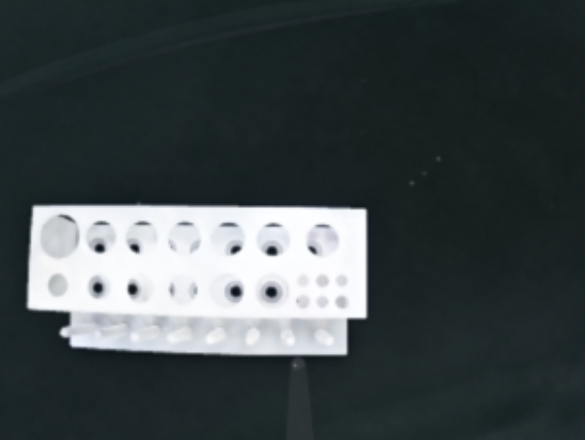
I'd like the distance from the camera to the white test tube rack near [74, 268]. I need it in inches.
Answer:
11.7 inches
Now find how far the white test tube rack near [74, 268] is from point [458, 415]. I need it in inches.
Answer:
12.9 inches
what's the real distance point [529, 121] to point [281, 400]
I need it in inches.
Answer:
13.6 inches
